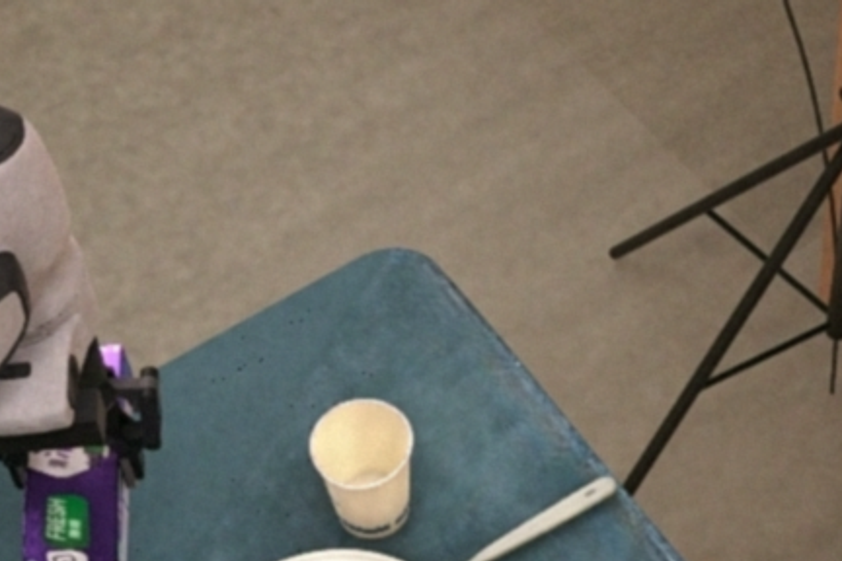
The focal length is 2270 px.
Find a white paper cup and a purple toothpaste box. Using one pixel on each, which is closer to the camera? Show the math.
White paper cup: at (359, 450), depth ≈ 165.2 cm
Purple toothpaste box: at (90, 503), depth ≈ 149.1 cm
Comparison: 149.1 < 165.2
Closer to the camera: purple toothpaste box
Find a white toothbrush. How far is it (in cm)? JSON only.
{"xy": [535, 524], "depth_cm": 163.1}
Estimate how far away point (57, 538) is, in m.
1.479
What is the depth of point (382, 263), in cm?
179.9
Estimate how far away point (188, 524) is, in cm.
166.9
